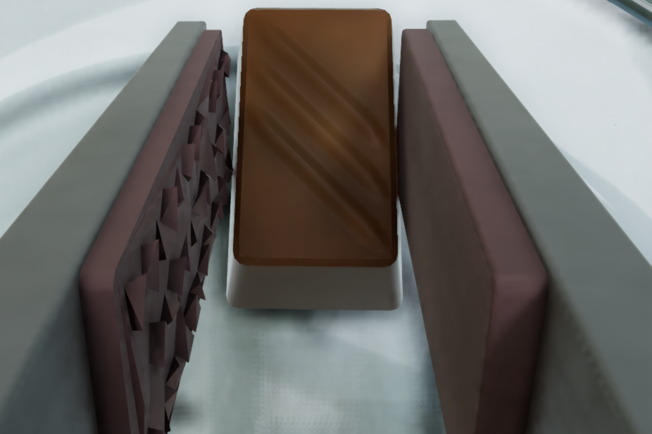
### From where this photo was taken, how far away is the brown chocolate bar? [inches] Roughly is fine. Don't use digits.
four inches

